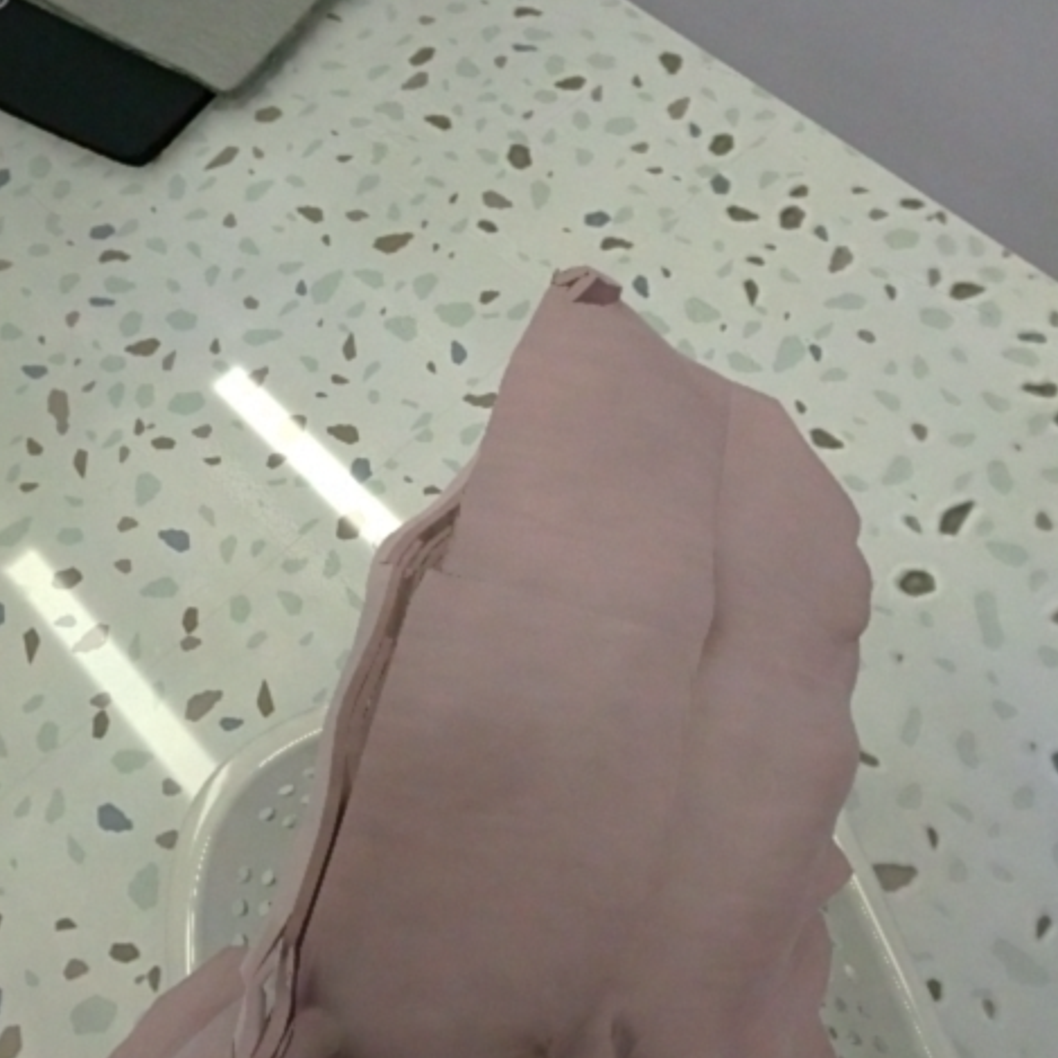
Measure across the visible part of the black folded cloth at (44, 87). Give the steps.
Real span ≈ 7.8 cm
Endpoints: (28, 123), (75, 25)
Apparent span = √((75 - 28)² + (123 - 25)²) = 109 px
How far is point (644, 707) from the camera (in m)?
0.108
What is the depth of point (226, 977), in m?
0.176
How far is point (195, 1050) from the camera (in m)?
0.142
